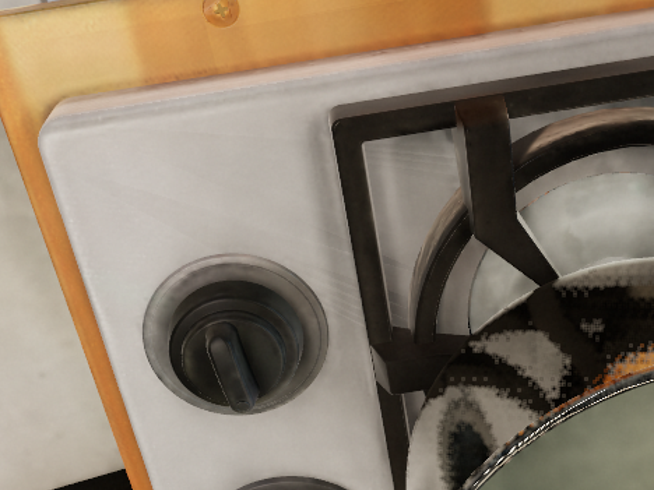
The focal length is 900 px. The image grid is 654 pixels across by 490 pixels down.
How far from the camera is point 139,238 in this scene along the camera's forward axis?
0.788ft

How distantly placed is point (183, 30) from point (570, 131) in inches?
3.94

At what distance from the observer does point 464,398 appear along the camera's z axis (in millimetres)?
198

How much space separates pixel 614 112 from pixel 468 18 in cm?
4.4

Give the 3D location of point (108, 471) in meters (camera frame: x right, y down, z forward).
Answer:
(-0.238, 0.248, 0.997)

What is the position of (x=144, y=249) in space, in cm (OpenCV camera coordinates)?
(-4.7, 0.1, 24.1)

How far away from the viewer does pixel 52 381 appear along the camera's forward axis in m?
0.949

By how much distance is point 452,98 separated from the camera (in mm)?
217

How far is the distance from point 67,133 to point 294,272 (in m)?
0.066

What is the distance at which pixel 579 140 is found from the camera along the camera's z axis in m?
0.216

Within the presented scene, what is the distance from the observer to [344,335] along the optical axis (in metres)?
0.253

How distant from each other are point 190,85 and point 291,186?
35 millimetres

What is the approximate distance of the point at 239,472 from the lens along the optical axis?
27.2 centimetres

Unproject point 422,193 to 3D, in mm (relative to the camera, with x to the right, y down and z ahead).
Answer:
(25, -13, 236)

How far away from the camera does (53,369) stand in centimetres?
94.3

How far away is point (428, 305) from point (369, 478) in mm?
70

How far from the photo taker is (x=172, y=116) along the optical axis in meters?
0.227
